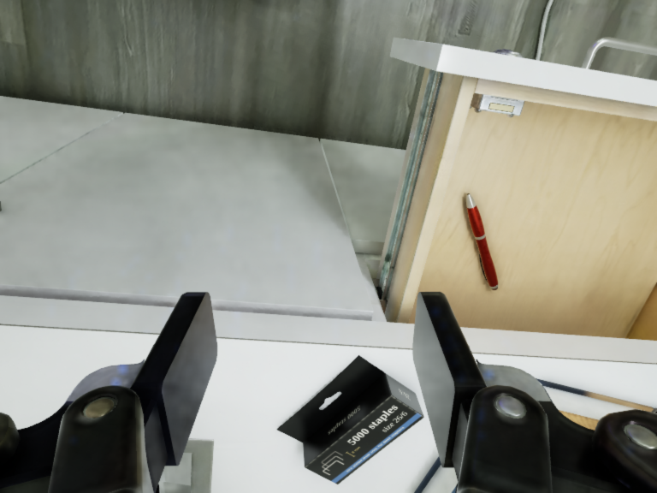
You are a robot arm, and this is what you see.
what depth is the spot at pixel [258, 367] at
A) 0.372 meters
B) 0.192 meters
A
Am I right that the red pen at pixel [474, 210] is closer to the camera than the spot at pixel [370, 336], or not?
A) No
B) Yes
A
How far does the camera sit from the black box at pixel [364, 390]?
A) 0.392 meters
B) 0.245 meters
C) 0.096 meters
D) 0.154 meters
A
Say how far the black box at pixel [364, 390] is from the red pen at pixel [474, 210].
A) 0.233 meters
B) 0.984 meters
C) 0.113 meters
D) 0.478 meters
A
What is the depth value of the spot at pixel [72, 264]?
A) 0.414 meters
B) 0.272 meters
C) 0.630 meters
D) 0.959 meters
A
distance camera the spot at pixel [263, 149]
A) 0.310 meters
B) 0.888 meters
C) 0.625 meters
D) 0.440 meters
B
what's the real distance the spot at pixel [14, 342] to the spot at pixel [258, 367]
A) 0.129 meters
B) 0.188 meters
B
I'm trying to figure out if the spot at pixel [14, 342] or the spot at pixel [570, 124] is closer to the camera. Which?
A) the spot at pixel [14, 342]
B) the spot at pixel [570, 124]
A
